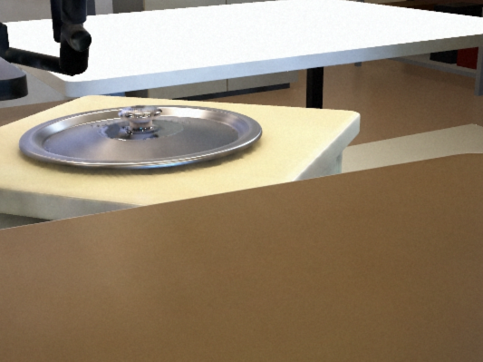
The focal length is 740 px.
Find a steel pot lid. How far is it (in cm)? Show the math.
Location: (178, 134)
Endpoints: (19, 143), (262, 130)
Size in the image = sqrt((262 - 19)^2 + (143 - 130)^2) = 243 px
Actual size: about 9.6 cm
Depth = focal length * actual size / size in the image = 740 * 9.6 / 243 = 29.2 cm
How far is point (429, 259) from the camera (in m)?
0.155
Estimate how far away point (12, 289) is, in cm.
14.5
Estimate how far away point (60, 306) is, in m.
0.139
